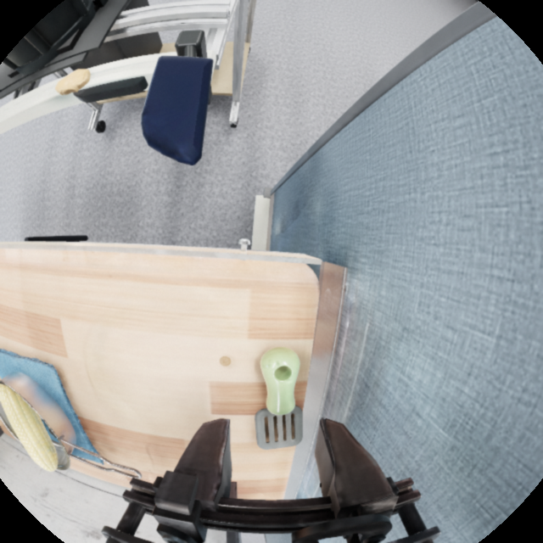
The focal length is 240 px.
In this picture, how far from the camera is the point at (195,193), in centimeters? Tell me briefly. Estimated at 61.2 centimeters.
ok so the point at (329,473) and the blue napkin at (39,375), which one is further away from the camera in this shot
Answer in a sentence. The blue napkin at (39,375) sits farther back.
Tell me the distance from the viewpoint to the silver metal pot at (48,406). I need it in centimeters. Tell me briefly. Close to 10.1 centimeters.
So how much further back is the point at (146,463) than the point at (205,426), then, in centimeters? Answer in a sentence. I'd say 5.9 centimeters.
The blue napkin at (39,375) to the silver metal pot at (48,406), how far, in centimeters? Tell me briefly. Best guess: 2.6 centimeters.
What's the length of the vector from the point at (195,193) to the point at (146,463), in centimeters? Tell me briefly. Around 62.3 centimeters, point to point.
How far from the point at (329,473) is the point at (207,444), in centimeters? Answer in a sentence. It's about 4.6 centimeters.
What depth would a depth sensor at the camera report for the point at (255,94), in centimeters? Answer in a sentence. That's 58.9 centimeters.
